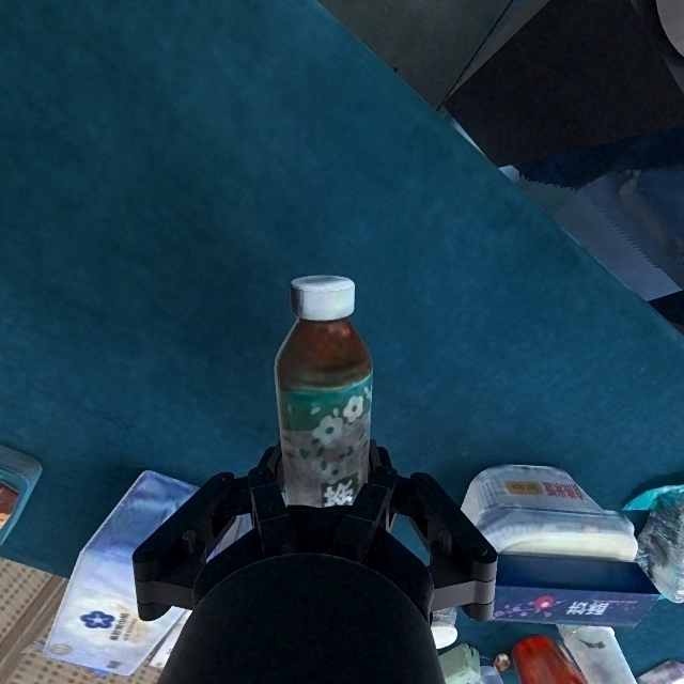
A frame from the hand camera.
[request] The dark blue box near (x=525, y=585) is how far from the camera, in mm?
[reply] roughly 294 mm
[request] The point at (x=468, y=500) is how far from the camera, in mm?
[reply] roughly 373 mm
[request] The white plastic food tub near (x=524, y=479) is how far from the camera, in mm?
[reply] roughly 351 mm
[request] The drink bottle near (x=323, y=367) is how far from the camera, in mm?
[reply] roughly 144 mm
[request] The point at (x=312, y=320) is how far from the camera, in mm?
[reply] roughly 143 mm
